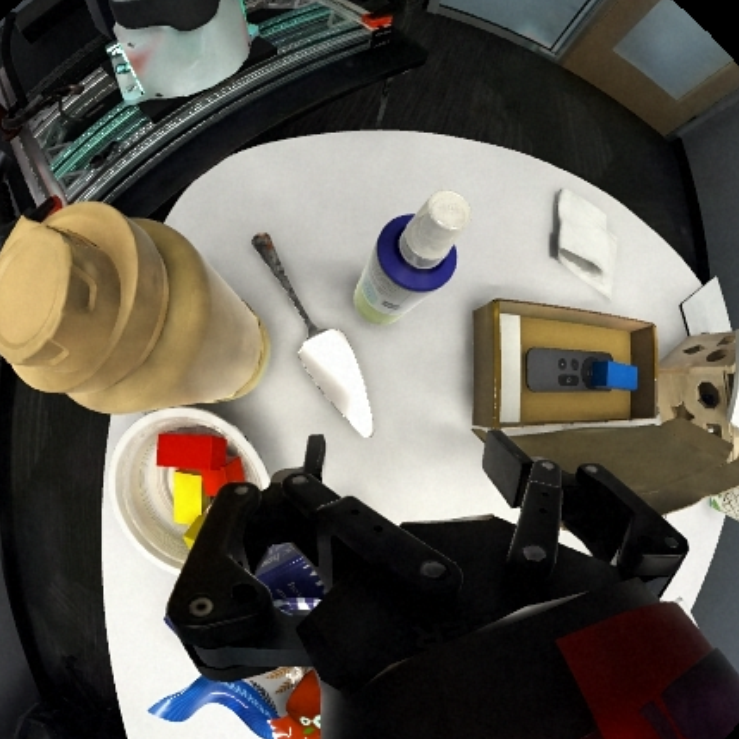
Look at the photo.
Prompt: distance camera the cardboard box at pixel column 607, row 407
A. 376mm B. 808mm
Response: A.

Prompt: In this picture, how far from the camera is the spray bottle cap at pixel column 448, row 219?
A. 99mm B. 338mm C. 224mm D. 149mm
Response: D.

Prompt: What's the depth to the cake server at pixel column 326, row 367?
A. 551mm B. 315mm C. 1676mm D. 961mm
Response: B.

Prompt: If you measured straight from the red block at pixel column 212, row 455 to the spray bottle cap at pixel column 448, row 219 with a ruler, what would you get?
A. 408mm B. 82mm C. 239mm D. 140mm
Response: C.

Prompt: Taking 190mm as the threshold, is the red block at pixel column 212, row 455 beyond it from the camera?
A. Yes B. No
Response: A.

Prompt: Out of the point at column 405, row 92 and the point at column 596, row 271, which is closer in?
A. the point at column 596, row 271 B. the point at column 405, row 92
Response: A.

Prompt: How far off is the point at column 691, row 500 from whoever took this picture?
A. 87mm B. 170mm
Response: B.

